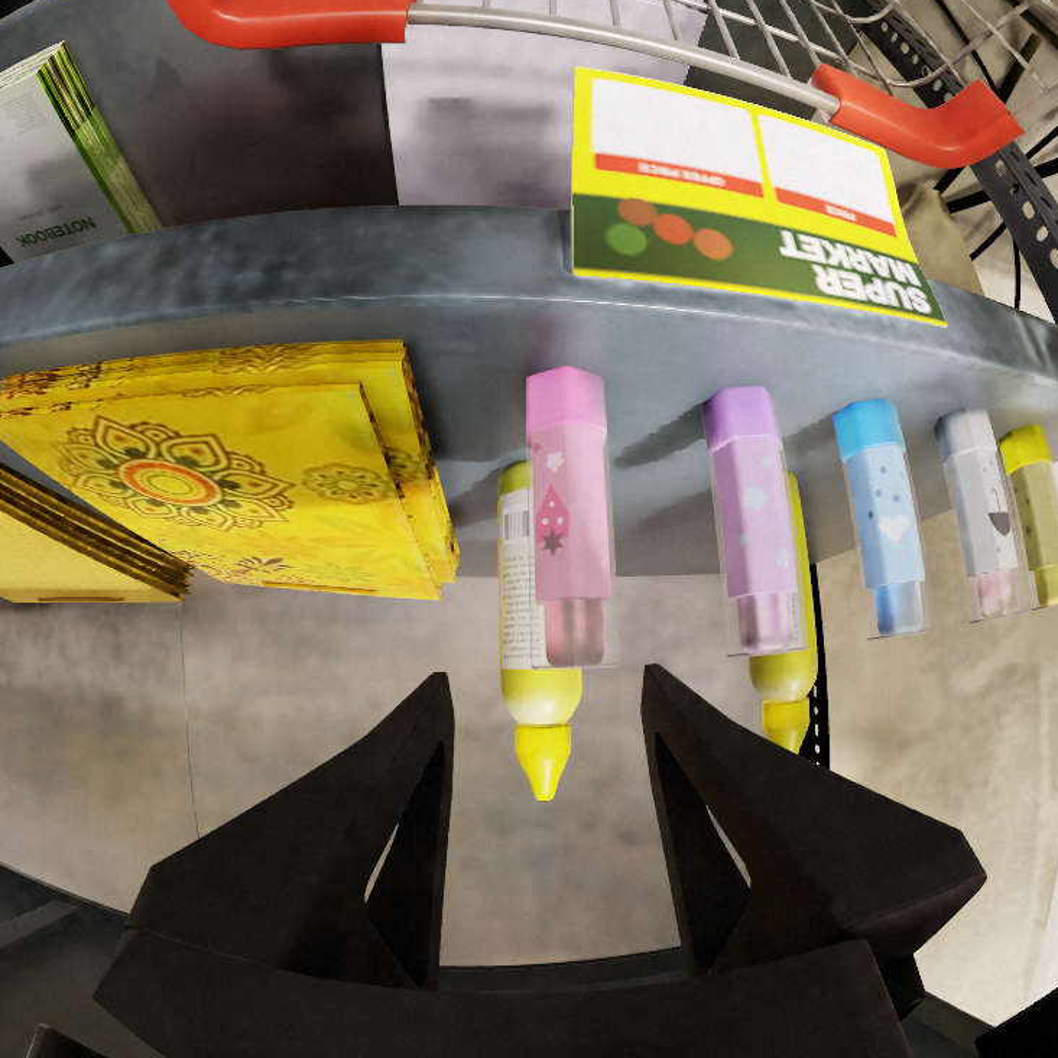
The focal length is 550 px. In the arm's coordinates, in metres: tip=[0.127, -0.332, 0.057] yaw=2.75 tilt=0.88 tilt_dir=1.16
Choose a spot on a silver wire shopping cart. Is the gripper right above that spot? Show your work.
Silver wire shopping cart: pixel (201, 6)
Going straight down, the gripper lands at: (538, 358)
Gap right in the image: about -0.102 m
Gap up in the image: about 0.071 m
Image right, in the arm's axes = (cos(yaw), sin(yaw)) = (cos(2.75), sin(2.75)) = (-0.924, 0.382)
Image up, in the arm's axes = (-sin(yaw), cos(yaw)) = (-0.382, -0.924)
Move = gap right * image right + gap up * image up = -0.102 * (-0.924, 0.382) + 0.071 * (-0.382, -0.924) = (0.067, -0.105) m
Goal = tip + move = (0.127, -0.332) + (0.067, -0.105) = (0.194, -0.437) m
Distance to move = sqrt(0.067^2 + (-0.105)^2) = 0.125 m
Lined up (within 0.02 m)? 0.125 >= 0.02, so no
